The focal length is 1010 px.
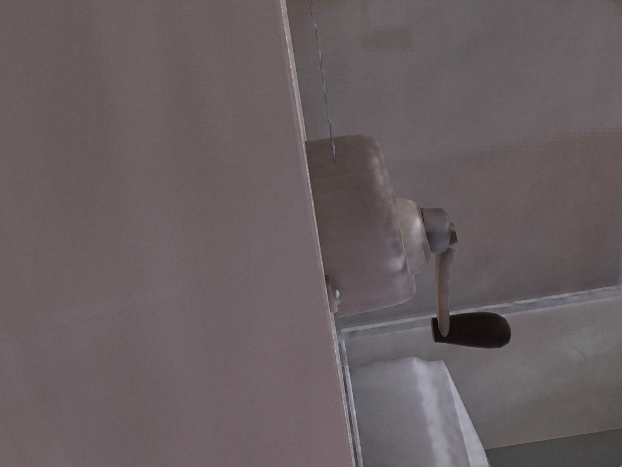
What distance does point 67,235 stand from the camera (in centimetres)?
55.1

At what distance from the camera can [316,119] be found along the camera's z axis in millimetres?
919

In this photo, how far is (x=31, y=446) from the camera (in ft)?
2.148

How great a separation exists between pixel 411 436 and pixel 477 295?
0.555 ft

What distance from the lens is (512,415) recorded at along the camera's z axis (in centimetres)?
116.5

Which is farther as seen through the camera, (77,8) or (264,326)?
(264,326)

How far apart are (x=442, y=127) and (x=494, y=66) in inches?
2.94

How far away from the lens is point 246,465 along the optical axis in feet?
2.246

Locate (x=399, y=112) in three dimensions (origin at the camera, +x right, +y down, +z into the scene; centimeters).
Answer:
(8.1, -11.1, 92.2)

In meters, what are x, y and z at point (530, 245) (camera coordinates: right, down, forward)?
(0.227, 0.012, 1.037)

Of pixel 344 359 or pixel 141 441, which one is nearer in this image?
pixel 141 441

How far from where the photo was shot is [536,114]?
93.6 centimetres

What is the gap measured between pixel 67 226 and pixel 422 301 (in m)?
0.590

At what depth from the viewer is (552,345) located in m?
1.105

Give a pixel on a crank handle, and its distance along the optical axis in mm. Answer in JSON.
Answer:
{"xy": [445, 240], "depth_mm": 699}

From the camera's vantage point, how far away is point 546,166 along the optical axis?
97.4 cm

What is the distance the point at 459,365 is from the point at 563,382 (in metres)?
0.127

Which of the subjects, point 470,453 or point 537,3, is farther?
point 470,453
